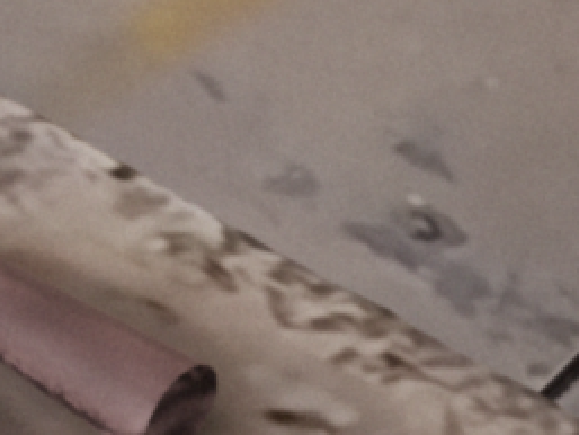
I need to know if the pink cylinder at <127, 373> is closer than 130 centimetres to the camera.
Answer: Yes
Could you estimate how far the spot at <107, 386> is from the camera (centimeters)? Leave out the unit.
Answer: 55.2
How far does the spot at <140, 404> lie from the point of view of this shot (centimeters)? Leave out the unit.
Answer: 54.5
